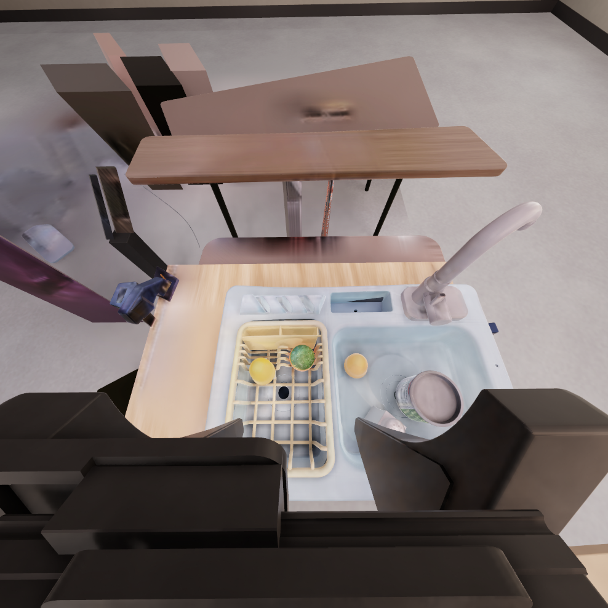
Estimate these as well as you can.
The camera is separated from the yellow dish rack at (294, 336) by 319 millimetres.
Between pixel (61, 440) and the faucet spout at (457, 263), the nearer to the camera turns out to be pixel (61, 440).
Measured from the camera, the blue clamp at (128, 302) is 355 millimetres away.
